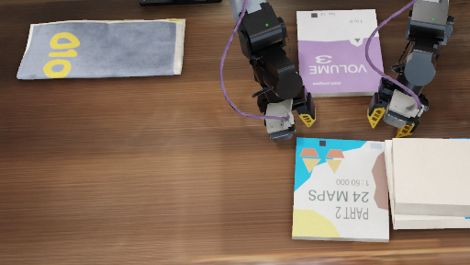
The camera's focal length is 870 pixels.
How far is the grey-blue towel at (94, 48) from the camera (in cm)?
202.1
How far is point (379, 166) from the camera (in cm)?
174.1
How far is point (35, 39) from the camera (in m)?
2.029
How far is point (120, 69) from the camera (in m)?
1.945
